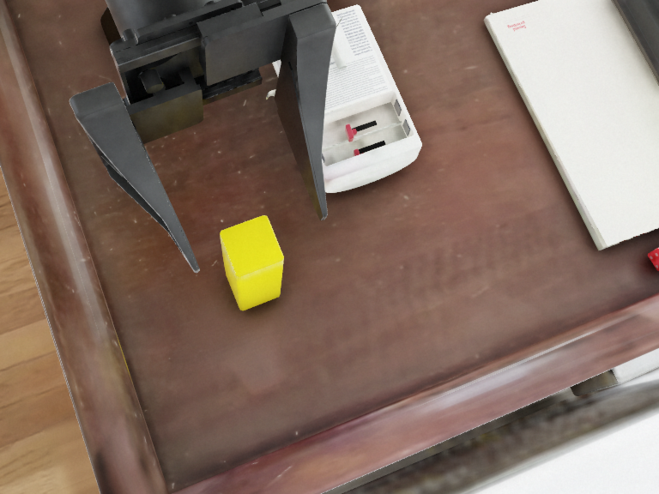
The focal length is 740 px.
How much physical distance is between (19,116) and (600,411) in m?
0.496

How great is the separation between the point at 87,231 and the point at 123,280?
4.0cm

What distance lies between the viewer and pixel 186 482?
0.431 meters

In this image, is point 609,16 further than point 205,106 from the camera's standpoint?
Yes

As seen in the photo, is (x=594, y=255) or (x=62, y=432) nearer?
(x=594, y=255)

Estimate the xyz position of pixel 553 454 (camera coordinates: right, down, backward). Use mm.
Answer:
(141, 130, -462)

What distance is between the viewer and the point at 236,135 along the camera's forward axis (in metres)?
0.499

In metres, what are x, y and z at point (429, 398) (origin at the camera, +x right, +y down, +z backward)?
(0.060, 0.091, -0.442)

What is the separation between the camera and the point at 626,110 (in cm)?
52.5

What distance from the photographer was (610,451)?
0.383 meters

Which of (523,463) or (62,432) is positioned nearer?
(523,463)

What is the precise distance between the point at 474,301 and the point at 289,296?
121mm

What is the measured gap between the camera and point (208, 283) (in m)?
0.467

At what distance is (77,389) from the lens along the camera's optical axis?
1.357 ft

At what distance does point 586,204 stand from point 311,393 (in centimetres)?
22.3

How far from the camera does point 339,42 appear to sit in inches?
18.91

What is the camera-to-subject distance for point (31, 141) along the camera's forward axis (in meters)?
0.462

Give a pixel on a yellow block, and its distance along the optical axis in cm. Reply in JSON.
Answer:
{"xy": [251, 286], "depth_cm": 41.6}
